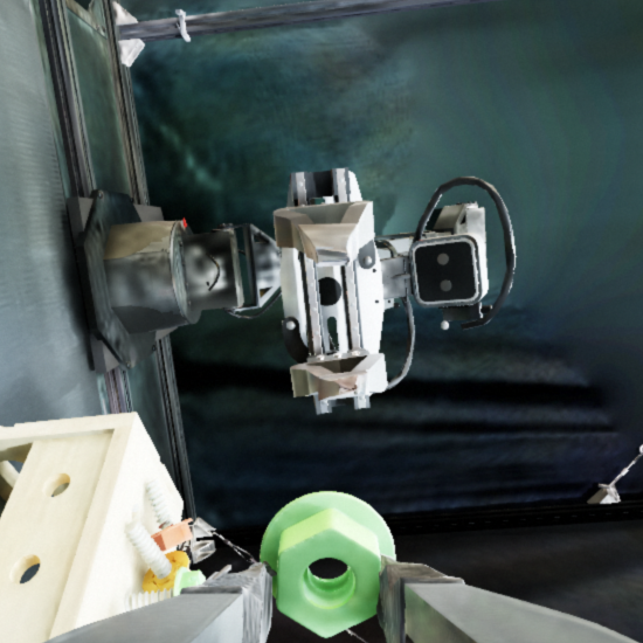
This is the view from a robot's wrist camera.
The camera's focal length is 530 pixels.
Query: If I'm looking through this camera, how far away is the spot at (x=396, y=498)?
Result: Estimated at 83.4 cm.
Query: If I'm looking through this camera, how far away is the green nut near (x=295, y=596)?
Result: Estimated at 12.6 cm.
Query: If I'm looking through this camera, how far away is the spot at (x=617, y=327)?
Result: Estimated at 77.8 cm.
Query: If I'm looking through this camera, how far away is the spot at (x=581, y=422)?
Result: Estimated at 79.5 cm.
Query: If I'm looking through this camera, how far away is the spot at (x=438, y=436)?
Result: Estimated at 80.5 cm.
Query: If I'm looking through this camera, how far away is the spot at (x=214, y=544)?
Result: Estimated at 83.1 cm.
